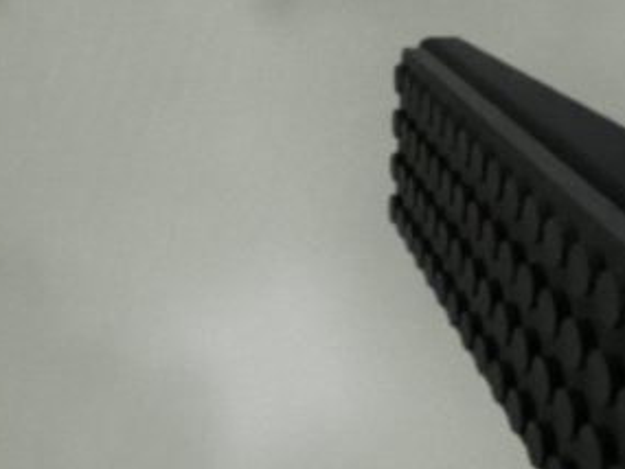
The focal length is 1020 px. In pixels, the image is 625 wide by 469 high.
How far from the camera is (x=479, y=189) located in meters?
0.08

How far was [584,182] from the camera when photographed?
0.07 meters

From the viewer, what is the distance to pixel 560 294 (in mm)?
67

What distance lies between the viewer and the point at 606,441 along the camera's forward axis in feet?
0.20

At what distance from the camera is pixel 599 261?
61 millimetres

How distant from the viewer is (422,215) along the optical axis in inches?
3.89

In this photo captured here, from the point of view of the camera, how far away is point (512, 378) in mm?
77
